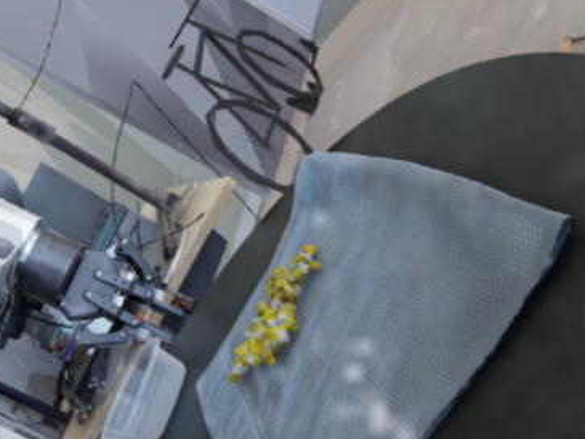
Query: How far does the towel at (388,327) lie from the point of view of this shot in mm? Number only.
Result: 461
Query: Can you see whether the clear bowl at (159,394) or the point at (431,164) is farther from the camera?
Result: clear bowl at (159,394)
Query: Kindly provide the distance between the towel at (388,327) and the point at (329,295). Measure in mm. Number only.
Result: 117
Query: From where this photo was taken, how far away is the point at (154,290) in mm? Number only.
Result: 670
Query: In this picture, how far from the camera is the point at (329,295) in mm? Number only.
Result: 572
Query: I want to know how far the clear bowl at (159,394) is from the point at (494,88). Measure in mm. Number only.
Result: 565
